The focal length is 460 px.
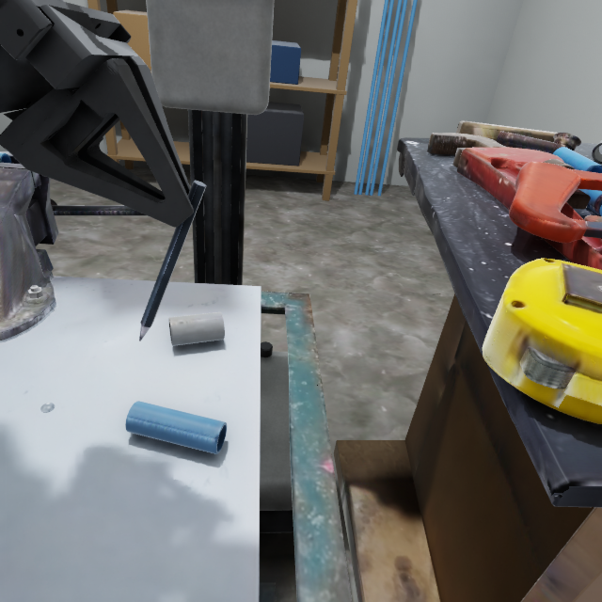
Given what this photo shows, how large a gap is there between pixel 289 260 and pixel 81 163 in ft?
6.405

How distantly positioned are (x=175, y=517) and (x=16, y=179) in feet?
1.101

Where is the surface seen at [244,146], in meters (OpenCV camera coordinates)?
(-0.104, -0.282, 0.834)

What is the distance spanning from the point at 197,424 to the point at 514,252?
0.836ft

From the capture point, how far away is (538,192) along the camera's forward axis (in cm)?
32.8

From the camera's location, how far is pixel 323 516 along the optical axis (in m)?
0.318

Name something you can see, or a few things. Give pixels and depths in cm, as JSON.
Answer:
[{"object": "dark blue pencil", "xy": [149, 319], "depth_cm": 28.0}, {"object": "orange handled hacksaw", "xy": [552, 184], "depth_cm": 34.4}]

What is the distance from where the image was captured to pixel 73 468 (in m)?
0.309

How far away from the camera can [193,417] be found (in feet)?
1.073

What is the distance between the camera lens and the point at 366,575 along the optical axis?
2.538ft

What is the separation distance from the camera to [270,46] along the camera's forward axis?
2.115 ft

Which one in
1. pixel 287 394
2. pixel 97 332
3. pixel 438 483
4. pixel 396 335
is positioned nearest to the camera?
pixel 97 332

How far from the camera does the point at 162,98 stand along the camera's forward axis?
2.169ft

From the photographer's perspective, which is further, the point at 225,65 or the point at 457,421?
the point at 457,421

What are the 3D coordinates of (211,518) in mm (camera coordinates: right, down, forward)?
(-57, 138, 290)

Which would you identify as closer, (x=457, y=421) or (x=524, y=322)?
(x=524, y=322)

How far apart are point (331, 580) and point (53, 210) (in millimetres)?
499

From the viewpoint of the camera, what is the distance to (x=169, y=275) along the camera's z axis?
0.267 metres
